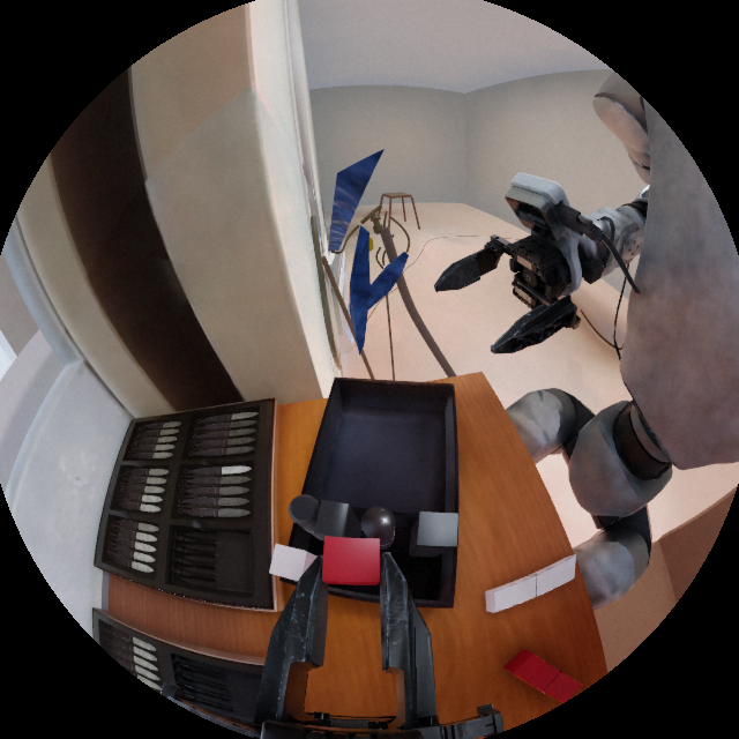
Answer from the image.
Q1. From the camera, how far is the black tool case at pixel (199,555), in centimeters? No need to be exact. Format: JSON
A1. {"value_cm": 17}

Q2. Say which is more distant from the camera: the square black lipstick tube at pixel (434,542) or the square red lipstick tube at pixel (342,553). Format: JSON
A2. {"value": "square black lipstick tube"}

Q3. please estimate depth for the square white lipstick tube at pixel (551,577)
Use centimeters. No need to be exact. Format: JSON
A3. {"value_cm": 13}

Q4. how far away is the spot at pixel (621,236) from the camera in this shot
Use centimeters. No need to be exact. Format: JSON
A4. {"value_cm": 16}

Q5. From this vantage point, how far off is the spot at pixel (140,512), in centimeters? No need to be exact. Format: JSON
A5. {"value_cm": 19}

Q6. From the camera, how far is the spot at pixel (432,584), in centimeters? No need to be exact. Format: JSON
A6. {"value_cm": 16}

